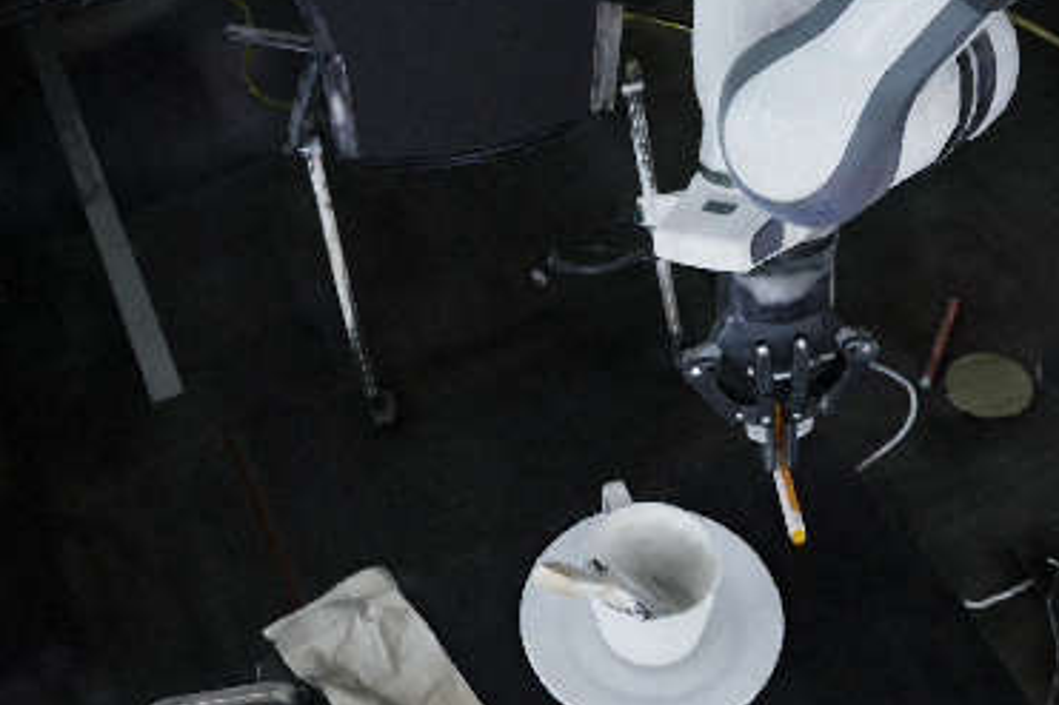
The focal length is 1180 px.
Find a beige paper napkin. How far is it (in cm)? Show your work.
Pixel: (386, 683)
Edge pixels: (329, 701), (430, 629)
Size in the image = √((430 - 329)² + (701 - 629)²) = 124 px
Real size ≈ 9.4 cm
Distance from the camera = focal length · real size / size in the image = 1180 · 9.4 / 124 = 89.5 cm
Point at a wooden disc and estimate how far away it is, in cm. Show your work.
Pixel: (991, 398)
Edge pixels: (945, 386), (1032, 386)
Size in the image = 1032 - 945 = 87 px
Real size ≈ 12.4 cm
Distance from the camera = focal length · real size / size in the image = 1180 · 12.4 / 87 = 168.2 cm
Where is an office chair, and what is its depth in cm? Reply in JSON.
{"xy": [478, 18], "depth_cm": 141.1}
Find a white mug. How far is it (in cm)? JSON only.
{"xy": [669, 549], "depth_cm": 86.1}
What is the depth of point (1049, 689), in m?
1.508
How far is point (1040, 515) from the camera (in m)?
1.655
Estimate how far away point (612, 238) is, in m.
2.099
